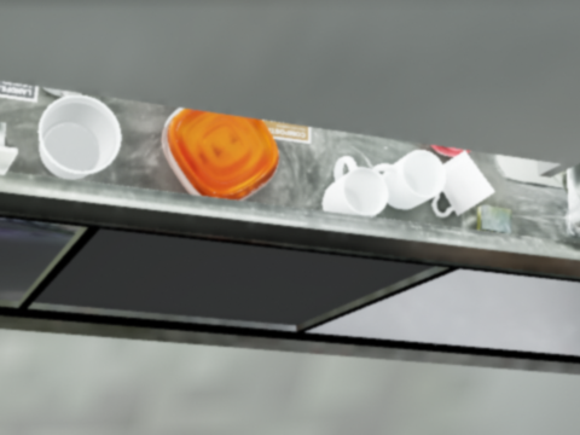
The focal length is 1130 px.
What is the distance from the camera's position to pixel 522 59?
105.7cm

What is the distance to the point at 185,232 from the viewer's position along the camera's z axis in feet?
5.574

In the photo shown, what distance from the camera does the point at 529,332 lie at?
2769 mm

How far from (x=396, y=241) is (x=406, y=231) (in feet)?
0.069

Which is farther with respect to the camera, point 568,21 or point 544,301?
point 544,301

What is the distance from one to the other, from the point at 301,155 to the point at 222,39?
0.790 metres

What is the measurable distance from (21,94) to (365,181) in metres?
0.541

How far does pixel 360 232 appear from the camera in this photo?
169.9cm

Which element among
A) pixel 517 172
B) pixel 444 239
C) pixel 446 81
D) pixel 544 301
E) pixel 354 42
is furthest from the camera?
pixel 544 301

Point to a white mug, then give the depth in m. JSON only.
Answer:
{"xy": [416, 168], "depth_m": 1.837}

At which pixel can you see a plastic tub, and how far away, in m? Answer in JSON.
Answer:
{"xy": [80, 128], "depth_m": 1.675}

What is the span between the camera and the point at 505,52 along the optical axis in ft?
3.419

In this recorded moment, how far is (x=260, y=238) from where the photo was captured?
1.731m

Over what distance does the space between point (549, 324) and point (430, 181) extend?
3.629 feet

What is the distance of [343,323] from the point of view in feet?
8.498

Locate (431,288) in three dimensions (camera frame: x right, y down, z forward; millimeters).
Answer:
(338, 168, 2699)

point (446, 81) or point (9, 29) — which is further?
point (446, 81)

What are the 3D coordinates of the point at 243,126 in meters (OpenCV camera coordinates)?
(-0.071, -0.139, 1.720)

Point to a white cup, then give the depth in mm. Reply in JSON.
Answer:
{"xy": [462, 197], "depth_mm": 1832}

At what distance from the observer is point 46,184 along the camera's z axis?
153.8 centimetres
